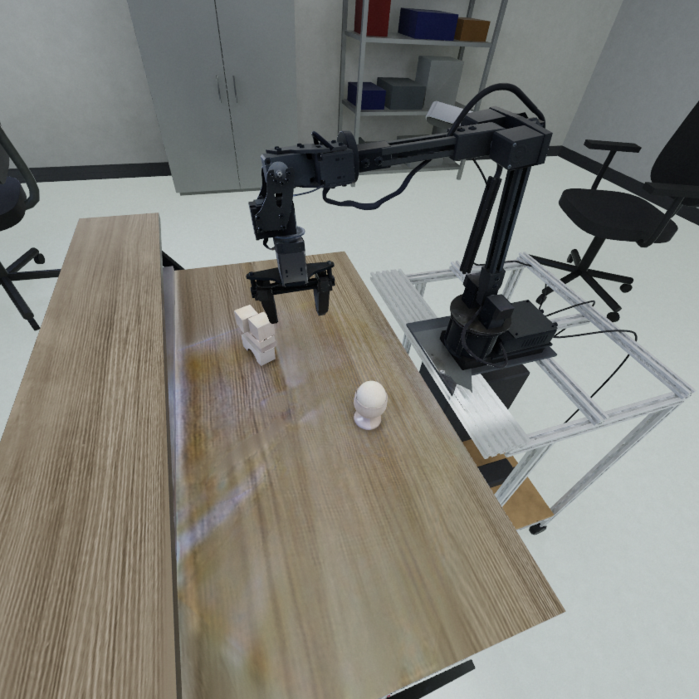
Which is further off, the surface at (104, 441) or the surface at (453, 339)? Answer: the surface at (453, 339)
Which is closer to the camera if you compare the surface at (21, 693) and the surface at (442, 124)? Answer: the surface at (21, 693)
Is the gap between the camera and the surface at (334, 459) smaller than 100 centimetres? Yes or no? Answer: yes
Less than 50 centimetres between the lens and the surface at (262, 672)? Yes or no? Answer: yes
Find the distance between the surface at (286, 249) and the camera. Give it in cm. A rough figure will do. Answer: 39 centimetres
